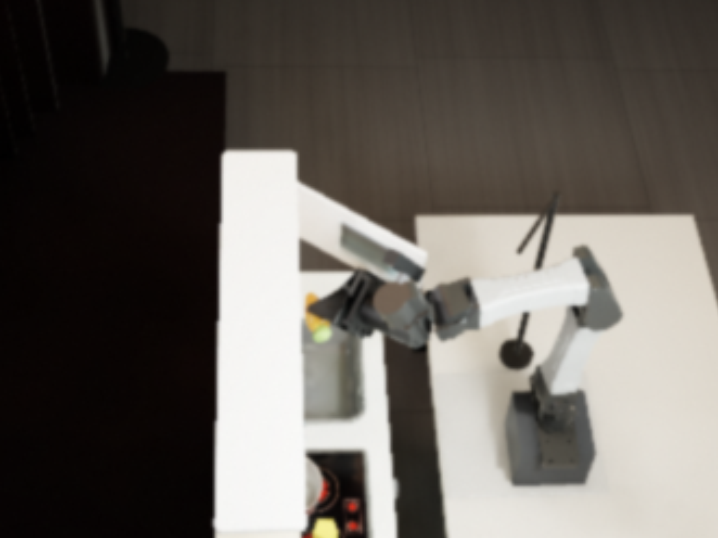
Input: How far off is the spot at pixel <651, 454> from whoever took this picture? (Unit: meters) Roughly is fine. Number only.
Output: 2.5
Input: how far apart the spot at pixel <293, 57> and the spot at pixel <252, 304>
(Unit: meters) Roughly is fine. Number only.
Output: 1.9
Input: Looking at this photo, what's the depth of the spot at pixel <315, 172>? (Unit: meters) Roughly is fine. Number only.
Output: 3.5
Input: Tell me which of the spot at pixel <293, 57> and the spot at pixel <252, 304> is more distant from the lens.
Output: spot at pixel <293, 57>
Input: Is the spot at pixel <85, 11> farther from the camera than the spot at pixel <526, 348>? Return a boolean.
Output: true
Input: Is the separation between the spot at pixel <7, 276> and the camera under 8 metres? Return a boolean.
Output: true
